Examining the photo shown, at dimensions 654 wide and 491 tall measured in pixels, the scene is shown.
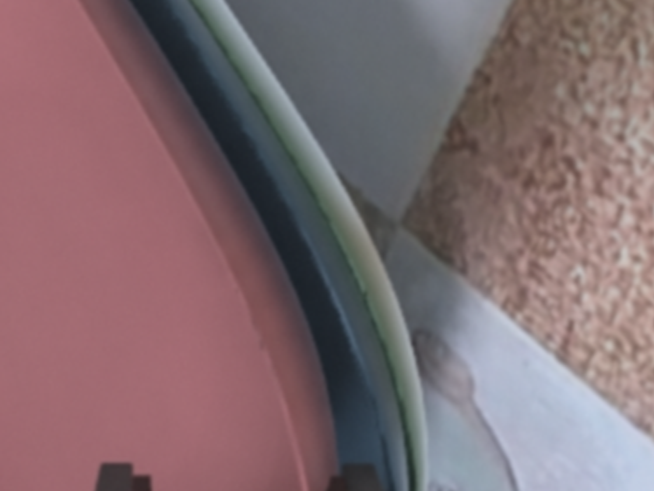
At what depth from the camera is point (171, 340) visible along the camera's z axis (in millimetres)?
187

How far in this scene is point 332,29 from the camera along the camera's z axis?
17.5 centimetres

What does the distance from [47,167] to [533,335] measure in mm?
79

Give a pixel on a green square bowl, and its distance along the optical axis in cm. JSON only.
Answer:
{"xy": [367, 277], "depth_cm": 14.5}

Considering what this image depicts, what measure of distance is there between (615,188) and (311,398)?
43 mm

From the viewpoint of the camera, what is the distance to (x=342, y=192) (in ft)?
0.51

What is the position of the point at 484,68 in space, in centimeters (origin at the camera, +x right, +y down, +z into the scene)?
(1.9, -2.1, 16.1)

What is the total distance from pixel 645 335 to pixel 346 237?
0.123 ft

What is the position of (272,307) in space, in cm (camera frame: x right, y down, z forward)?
(-0.6, 0.6, 13.7)

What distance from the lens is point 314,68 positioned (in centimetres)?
17.9

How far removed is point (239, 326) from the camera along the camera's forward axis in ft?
0.57

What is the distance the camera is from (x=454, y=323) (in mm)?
173

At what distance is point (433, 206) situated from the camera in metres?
0.17

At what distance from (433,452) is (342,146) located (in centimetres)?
4.4

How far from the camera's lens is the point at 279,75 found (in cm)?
18.3
